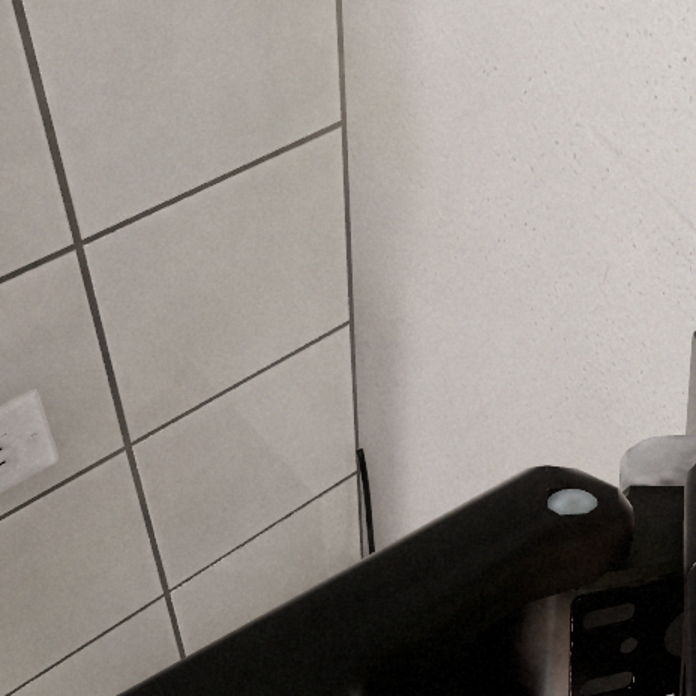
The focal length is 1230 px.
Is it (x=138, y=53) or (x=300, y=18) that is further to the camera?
(x=300, y=18)

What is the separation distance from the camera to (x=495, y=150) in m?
0.72

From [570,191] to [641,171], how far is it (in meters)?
0.06

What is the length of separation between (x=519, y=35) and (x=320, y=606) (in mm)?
581

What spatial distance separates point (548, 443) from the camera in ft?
2.73

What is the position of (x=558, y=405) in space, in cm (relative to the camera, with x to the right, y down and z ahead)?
(13.8, 3.8, 79.7)

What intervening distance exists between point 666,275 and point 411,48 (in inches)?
8.65

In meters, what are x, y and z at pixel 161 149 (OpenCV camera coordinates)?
(-0.114, -0.123, 0.767)

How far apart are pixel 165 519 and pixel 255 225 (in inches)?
10.89

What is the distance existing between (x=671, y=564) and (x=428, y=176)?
2.274ft

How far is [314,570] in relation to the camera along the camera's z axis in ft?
3.97

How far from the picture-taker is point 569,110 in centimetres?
64.0

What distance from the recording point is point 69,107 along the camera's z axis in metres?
0.71

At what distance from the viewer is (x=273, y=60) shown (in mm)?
777

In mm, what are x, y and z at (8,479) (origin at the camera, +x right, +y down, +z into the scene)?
(-224, 86, 860)

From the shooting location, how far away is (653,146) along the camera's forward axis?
0.60 meters

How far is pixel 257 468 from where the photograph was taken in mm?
1045

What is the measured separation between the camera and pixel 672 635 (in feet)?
0.39

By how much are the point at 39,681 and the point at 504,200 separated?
22.63 inches
